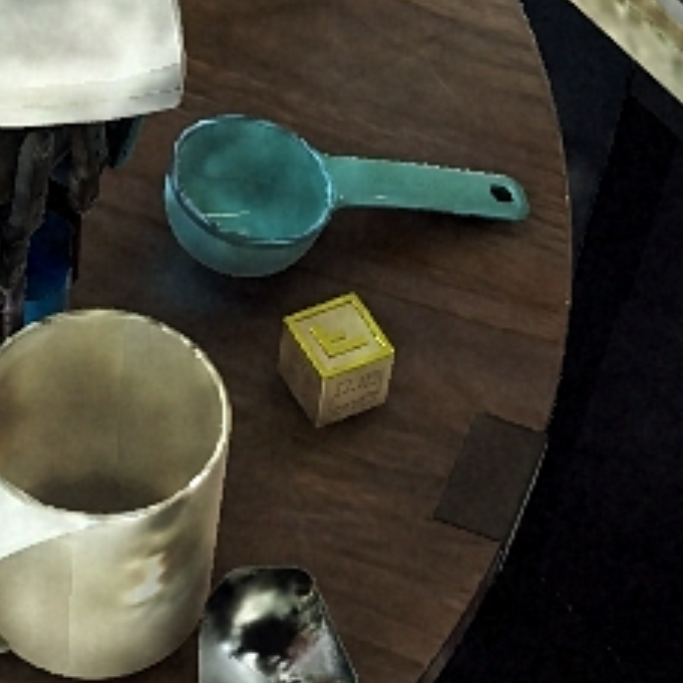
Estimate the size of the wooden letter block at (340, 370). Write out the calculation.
Real size ~ 4.1 cm
Endpoints: (315, 307), (357, 411)
Apparent size = sqrt((357 - 315)**2 + (411 - 307)**2) = 112 px
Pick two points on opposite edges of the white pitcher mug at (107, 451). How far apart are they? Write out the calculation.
Real size ~ 12.0 cm
Endpoints: (9, 649), (169, 328)
Apparent size = sqrt((169 - 9)**2 + (649 - 328)**2) = 359 px
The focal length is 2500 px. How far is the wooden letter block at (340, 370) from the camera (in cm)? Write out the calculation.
Depth = focal length * real size / apparent size = 2500 * 4.1 / 112 = 91.5 cm
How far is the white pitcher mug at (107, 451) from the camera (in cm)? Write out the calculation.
Depth = focal length * real size / apparent size = 2500 * 12.0 / 359 = 83.6 cm
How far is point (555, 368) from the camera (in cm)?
91.0
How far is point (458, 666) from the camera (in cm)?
201.9
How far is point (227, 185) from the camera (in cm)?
93.5
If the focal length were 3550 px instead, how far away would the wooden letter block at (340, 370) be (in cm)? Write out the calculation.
Depth = focal length * real size / apparent size = 3550 * 4.1 / 112 = 130.0 cm
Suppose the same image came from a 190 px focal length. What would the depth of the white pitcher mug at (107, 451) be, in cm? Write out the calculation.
Depth = focal length * real size / apparent size = 190 * 12.0 / 359 = 6.4 cm
